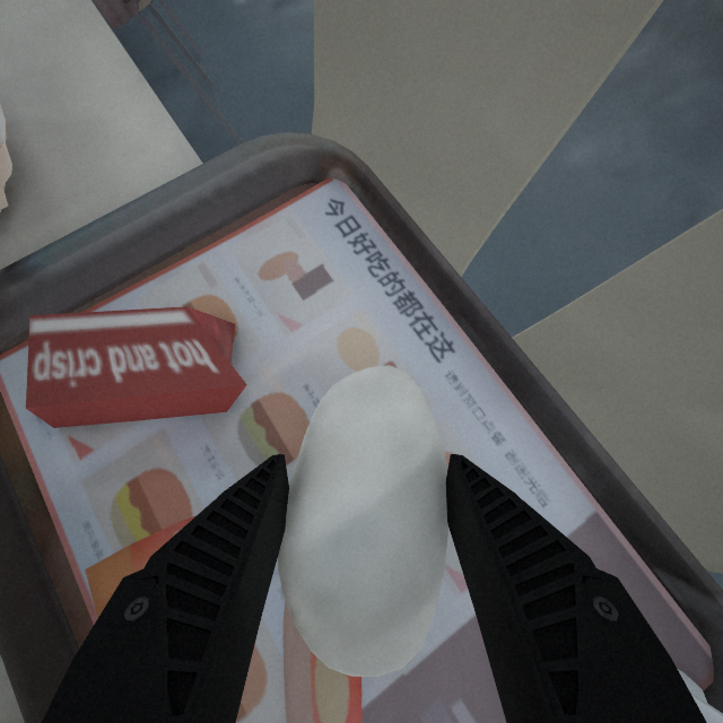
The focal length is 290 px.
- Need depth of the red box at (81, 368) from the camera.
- 13.8 cm.
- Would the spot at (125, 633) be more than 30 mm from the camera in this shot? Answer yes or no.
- yes
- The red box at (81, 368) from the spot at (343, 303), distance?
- About 13.8 cm, straight-line.
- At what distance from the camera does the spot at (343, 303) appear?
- Close to 19.0 cm.
